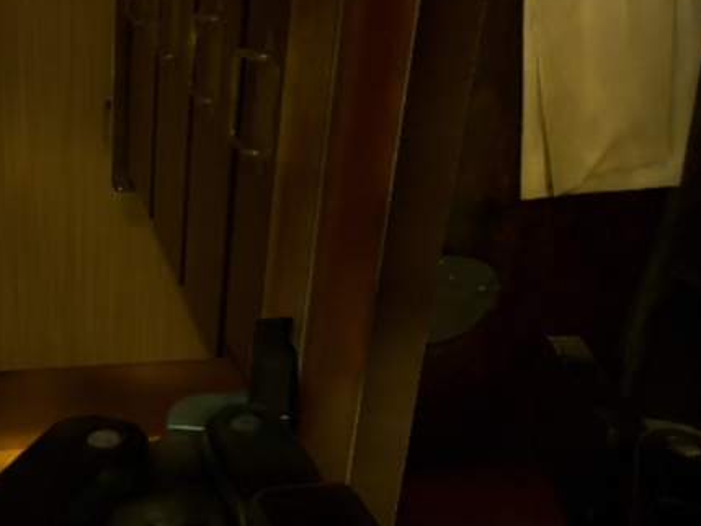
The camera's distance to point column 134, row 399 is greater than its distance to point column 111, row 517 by 47.1 centimeters.
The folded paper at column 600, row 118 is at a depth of 52.0 centimeters.
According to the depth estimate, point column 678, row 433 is 13.4 centimeters from the camera.
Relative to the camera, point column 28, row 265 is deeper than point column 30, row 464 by 116.2 centimeters.
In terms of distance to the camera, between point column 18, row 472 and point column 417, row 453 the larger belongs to point column 417, row 453.
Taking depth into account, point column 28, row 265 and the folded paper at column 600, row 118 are 95.7 centimeters apart.
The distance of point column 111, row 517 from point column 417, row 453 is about 47.8 centimeters.
